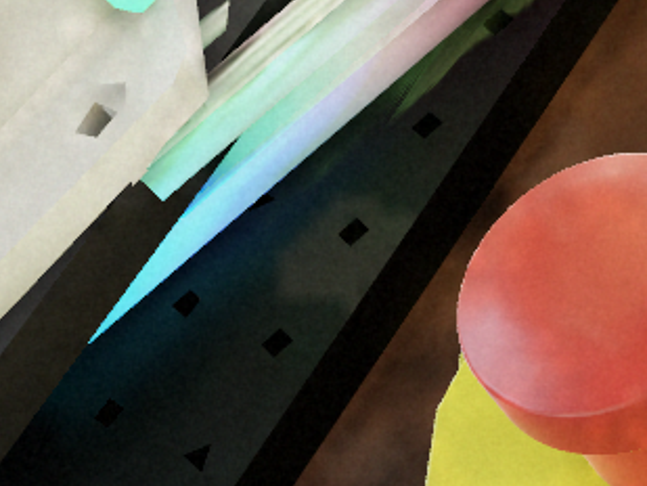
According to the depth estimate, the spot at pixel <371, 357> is 388 mm from the camera.
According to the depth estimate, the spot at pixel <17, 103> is 400 mm from the camera.
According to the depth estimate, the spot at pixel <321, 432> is 383 mm from the camera.
